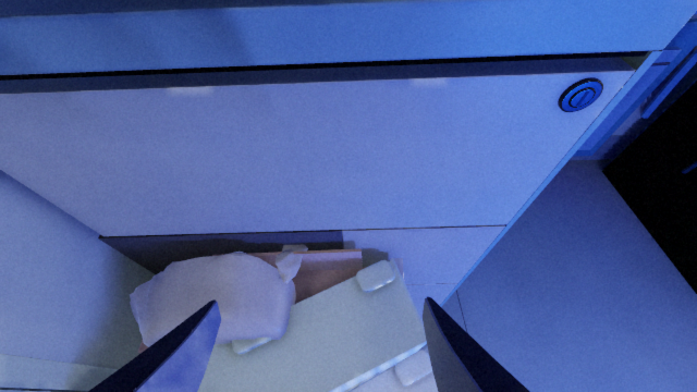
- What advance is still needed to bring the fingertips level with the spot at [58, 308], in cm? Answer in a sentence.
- To be level with the spot at [58, 308], the gripper must still advance 9.2 centimetres.
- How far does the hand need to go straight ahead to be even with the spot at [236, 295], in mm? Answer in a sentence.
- For the fingertips to be even with the spot at [236, 295], the arm must advance 108 millimetres.
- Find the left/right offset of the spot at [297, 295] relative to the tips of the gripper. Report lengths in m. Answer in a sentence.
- The lateral move that lines the hand up with the spot at [297, 295] is 0.041 metres left.
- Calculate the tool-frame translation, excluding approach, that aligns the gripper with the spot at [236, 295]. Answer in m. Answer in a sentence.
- To center the spot at [236, 295] on the tool axis, the gripper moves 0.085 metres left and 0.094 metres down.
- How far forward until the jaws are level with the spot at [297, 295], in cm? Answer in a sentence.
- The forward distance from the fingertips along the gripper's pointing direction to the spot at [297, 295] is 15.0 centimetres.
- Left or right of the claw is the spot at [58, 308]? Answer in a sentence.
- In the photo, the spot at [58, 308] is found to the left of the gripper.
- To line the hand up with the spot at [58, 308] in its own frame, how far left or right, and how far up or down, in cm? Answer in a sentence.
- The alignment correction needed for the spot at [58, 308] in the gripper's frame is 22.4 centimetres left and 9.1 centimetres down.
